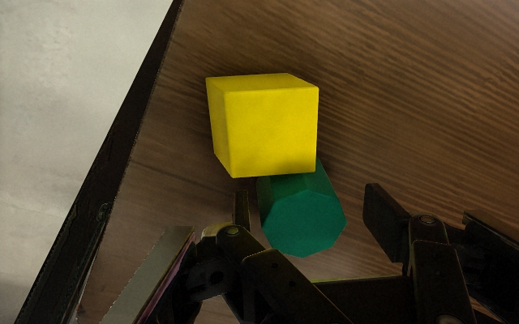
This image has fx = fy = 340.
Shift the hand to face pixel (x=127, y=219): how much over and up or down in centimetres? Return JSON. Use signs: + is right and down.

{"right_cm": -9.8, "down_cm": 2.0}

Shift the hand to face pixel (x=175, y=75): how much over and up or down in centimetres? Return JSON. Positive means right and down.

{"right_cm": -6.2, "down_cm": -6.2}

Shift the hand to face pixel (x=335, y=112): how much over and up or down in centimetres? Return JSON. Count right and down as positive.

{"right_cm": 1.6, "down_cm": -4.3}

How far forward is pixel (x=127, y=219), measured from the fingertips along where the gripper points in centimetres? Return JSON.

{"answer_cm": 2.1}

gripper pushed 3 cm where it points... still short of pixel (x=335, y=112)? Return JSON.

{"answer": false}

